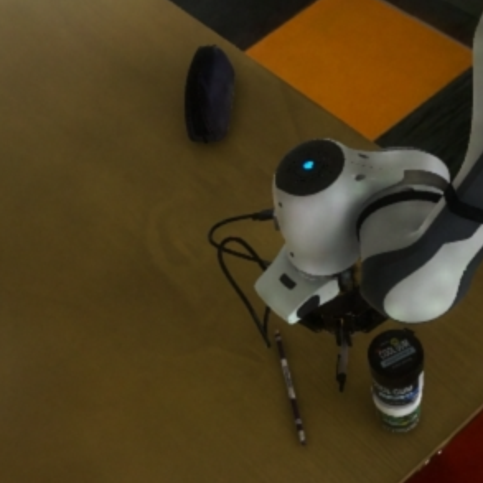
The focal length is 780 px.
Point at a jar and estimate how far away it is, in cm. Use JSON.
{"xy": [398, 398], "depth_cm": 91.8}
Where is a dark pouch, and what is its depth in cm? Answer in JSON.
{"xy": [216, 71], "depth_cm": 135.3}
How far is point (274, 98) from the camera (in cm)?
138.0
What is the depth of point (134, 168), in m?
1.353
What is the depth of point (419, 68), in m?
2.384
